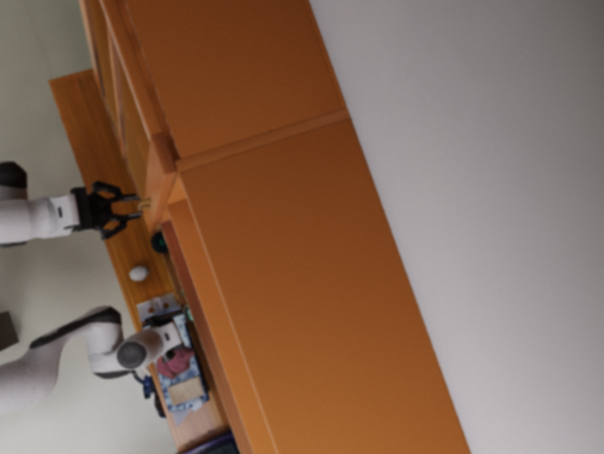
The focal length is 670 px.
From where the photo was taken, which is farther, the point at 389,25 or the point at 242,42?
the point at 242,42

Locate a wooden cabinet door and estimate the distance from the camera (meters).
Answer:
(111,42), 1.104 meters

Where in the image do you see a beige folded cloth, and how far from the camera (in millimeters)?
(189,387), 2095 millimeters

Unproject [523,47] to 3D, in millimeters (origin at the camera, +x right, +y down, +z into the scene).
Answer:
(205, -167, 624)

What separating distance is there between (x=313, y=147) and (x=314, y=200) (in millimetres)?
83

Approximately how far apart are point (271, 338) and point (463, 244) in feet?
1.070

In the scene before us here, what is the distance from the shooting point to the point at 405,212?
0.998m

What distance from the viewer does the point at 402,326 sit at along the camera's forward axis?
1.060 metres

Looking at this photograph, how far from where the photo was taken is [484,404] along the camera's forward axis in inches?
38.07

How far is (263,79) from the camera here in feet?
3.409

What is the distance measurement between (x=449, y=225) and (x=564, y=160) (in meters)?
0.267

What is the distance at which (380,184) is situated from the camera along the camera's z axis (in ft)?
3.453

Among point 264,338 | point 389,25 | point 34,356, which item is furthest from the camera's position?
point 34,356

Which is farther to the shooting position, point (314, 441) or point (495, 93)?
point (314, 441)

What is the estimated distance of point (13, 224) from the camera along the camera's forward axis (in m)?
1.332

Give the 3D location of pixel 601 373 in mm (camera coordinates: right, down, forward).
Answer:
(301, 147, 683)

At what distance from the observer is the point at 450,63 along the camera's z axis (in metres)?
0.749

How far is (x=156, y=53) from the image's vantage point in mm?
1003

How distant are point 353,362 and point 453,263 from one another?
0.239 meters
